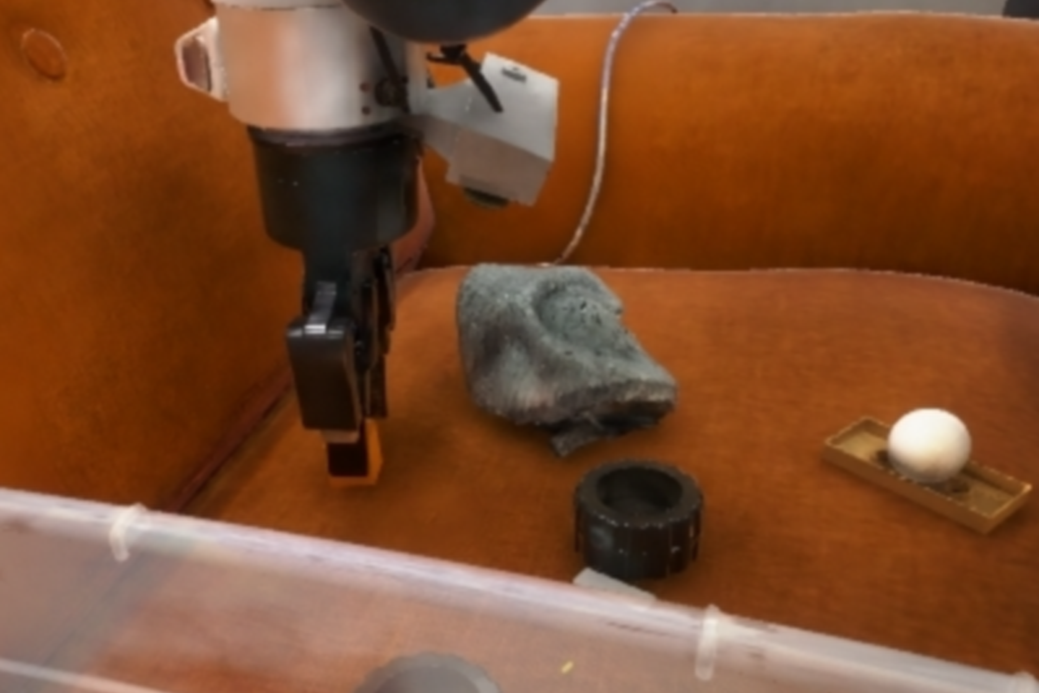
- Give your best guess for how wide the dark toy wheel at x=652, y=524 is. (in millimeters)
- 58 mm
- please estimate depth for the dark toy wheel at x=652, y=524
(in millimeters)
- 433 mm
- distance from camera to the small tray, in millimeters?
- 470 mm
